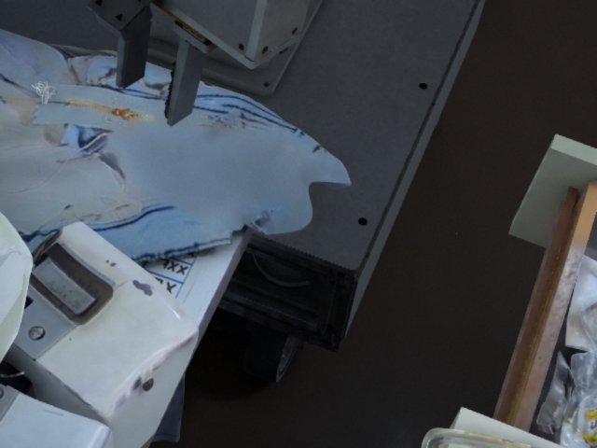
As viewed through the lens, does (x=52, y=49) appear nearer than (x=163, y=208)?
No

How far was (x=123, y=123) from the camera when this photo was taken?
2.690 ft

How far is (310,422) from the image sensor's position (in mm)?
1561

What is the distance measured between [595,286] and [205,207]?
1.121 ft

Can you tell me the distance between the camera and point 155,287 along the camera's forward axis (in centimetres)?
67.1

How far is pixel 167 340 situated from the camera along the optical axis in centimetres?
65.2

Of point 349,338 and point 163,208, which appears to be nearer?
point 163,208

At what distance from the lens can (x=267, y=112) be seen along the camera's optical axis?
0.854 metres

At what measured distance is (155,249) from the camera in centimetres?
78.6

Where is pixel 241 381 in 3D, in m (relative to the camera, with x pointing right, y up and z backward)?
(-0.075, -0.206, -1.585)

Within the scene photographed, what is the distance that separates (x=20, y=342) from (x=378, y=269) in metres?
1.094

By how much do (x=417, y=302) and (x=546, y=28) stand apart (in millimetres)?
584

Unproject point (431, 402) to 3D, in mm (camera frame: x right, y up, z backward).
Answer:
(175, -235, -1592)

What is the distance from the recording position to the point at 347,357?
1.618m

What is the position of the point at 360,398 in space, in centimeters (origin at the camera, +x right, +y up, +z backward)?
(8.1, -22.8, -158.7)

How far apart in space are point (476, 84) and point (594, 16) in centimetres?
26.9

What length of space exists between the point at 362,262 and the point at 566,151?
12.34 inches

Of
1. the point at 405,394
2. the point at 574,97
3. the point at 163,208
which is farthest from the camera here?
the point at 574,97

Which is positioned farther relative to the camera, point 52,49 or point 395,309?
point 395,309

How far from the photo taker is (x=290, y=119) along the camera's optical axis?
4.295 feet

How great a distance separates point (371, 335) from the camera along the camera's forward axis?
5.380ft

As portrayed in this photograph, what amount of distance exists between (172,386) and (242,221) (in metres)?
0.160

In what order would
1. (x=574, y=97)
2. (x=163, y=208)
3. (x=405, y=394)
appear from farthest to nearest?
(x=574, y=97) → (x=405, y=394) → (x=163, y=208)
